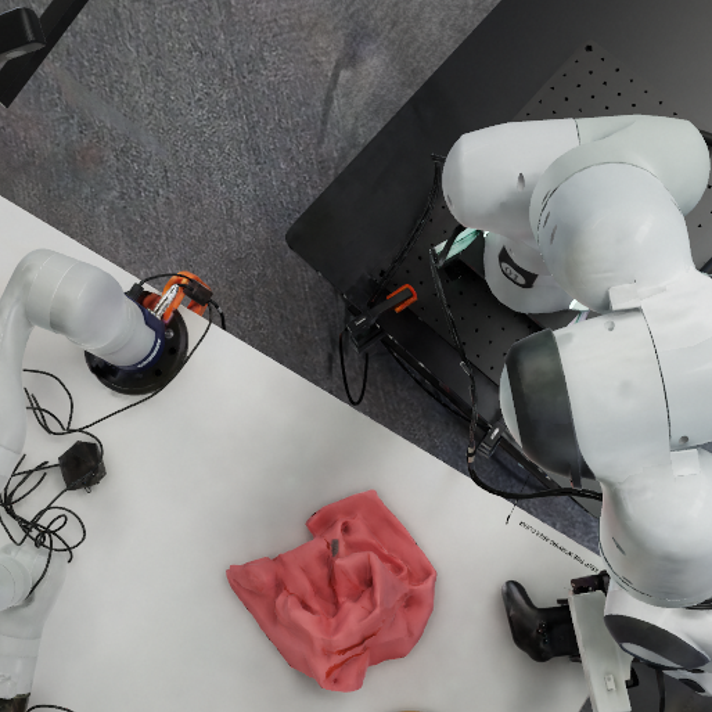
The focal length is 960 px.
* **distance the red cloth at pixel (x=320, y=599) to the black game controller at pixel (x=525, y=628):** 27cm
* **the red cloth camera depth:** 131cm
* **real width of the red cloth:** 24cm
